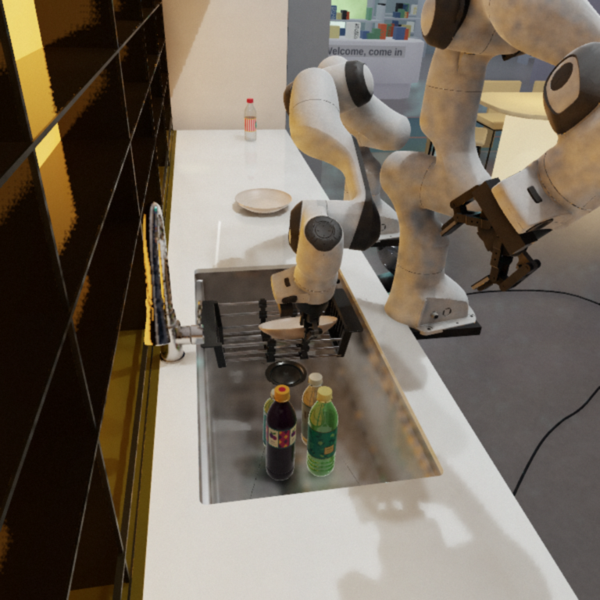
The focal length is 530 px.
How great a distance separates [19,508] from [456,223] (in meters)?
0.636

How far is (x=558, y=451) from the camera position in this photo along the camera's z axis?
2.065 meters

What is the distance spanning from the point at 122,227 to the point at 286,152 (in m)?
1.560

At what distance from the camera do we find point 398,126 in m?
1.477

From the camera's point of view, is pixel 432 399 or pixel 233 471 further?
pixel 233 471

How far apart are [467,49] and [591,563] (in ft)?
5.202

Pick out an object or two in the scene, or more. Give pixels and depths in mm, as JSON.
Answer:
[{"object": "clear water bottle", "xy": [249, 108], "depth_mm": 2519}, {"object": "chrome faucet", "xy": [158, 316], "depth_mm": 813}, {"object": "dish rack", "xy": [211, 318], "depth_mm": 1316}, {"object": "dark bottle", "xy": [284, 444], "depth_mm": 1088}, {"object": "clear green bottle", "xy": [324, 443], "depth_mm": 1107}, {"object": "beige plate", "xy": [274, 204], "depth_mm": 1884}]

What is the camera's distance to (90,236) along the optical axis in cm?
62.6

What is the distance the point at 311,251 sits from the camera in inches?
37.81

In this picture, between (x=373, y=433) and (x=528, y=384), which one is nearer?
(x=373, y=433)

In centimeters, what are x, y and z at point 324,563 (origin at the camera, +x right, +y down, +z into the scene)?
(3.4, 36.6, 73.9)

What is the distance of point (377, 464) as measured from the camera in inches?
47.06

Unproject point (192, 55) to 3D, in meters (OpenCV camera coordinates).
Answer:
(-0.518, -1.181, 2.571)

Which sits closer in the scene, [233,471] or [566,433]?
[233,471]

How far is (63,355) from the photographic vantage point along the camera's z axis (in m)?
0.510

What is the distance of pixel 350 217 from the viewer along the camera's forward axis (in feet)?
3.392

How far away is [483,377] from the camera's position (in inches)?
95.86

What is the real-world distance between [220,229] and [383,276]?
1.510 m
